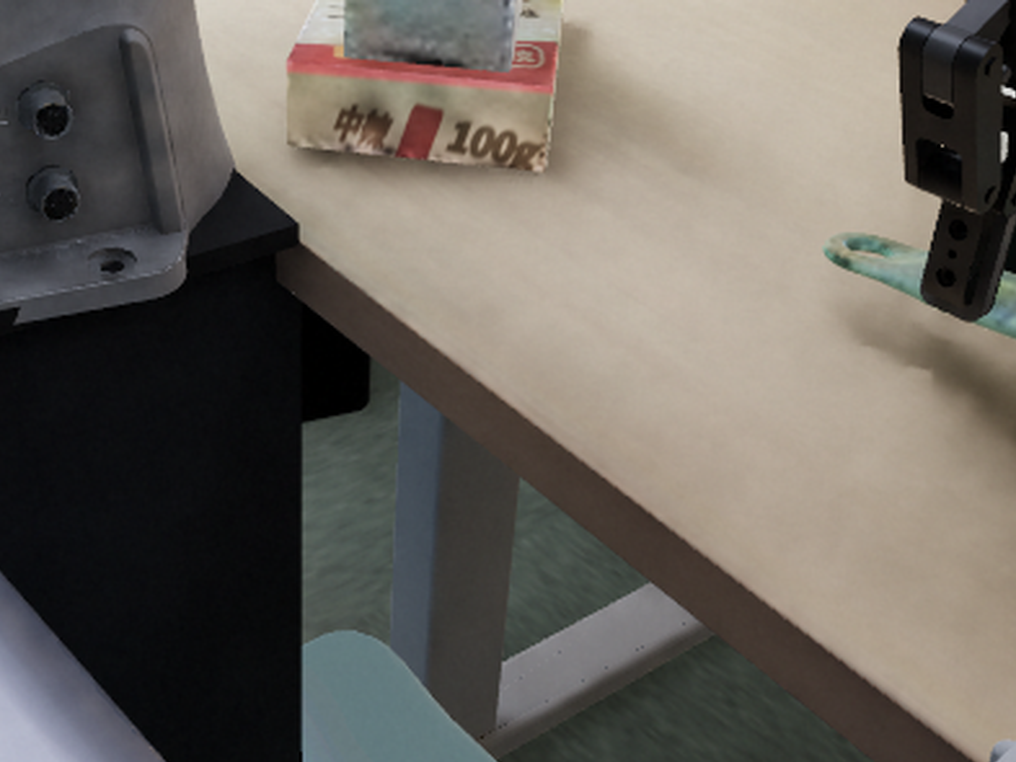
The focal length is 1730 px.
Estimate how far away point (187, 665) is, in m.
0.729
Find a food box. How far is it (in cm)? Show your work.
Pixel: (365, 104)
Opposite edges: (287, 59), (555, 87)
Size in the image = sqrt((555 - 287)**2 + (87 - 59)**2) = 269 px
Actual size ~ 10.1 cm
Depth = focal length * actual size / size in the image = 1730 * 10.1 / 269 = 65.0 cm
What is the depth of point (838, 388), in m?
0.556
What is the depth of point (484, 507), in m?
1.247
